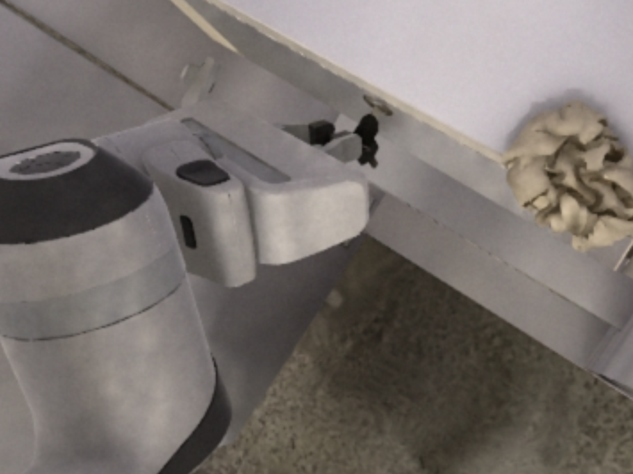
spatial distance pixel (91, 129) to the beige cloth at (614, 207) (cm): 47
pixel (75, 453) camera depth (cm): 33
camera-nearest of pixel (614, 155) and pixel (91, 129): pixel (614, 155)
camera range to pixel (302, 138) (cm): 53
which nearer the beige cloth at (614, 207) or pixel (95, 310): pixel (95, 310)
pixel (321, 296) vs pixel (494, 175) nearer camera: pixel (494, 175)
